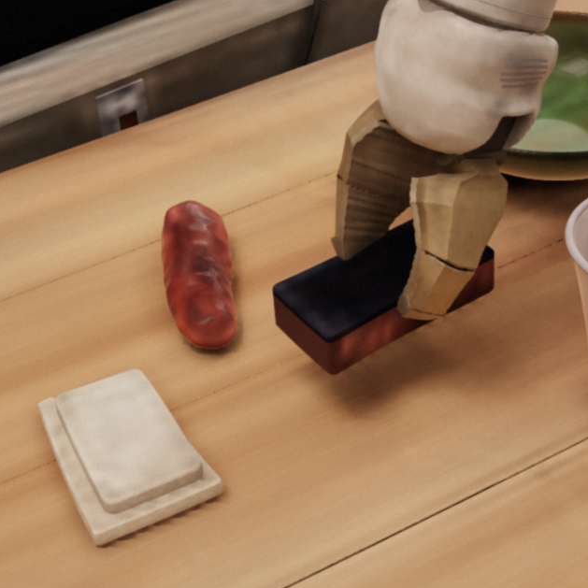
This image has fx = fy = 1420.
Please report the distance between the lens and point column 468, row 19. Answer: ~73.5cm
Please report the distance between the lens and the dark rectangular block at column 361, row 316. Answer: ~78.6cm
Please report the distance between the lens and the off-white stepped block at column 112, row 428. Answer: ~79.2cm
